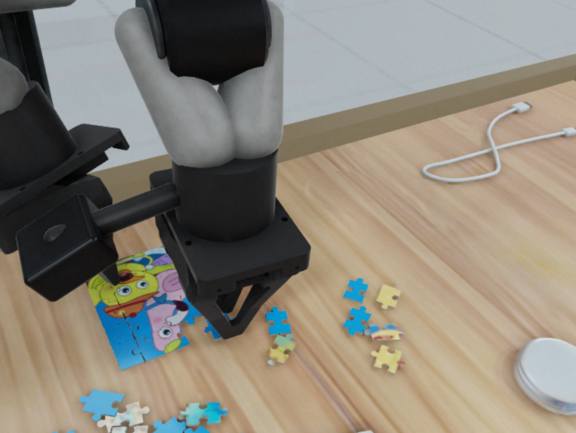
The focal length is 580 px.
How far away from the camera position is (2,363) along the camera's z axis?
1.244 ft

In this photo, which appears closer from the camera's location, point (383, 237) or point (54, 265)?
point (54, 265)

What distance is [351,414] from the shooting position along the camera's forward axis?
36.1 cm

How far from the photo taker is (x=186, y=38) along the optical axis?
0.885ft

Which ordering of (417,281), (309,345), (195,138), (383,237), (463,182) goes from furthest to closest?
(463,182), (383,237), (417,281), (309,345), (195,138)

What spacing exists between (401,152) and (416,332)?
0.810ft

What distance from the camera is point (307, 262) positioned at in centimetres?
32.1

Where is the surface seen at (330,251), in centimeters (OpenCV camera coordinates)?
(3.5, 2.9, 48.0)

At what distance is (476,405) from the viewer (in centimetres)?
37.1

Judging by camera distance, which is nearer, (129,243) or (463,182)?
(129,243)

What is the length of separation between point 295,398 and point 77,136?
230mm

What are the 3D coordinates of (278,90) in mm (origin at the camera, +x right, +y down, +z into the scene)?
(-4, -65, 303)

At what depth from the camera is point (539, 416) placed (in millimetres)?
366

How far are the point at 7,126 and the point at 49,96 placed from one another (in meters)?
0.53

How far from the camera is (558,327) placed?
1.403 ft

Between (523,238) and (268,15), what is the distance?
33.3cm

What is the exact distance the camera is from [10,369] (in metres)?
0.38
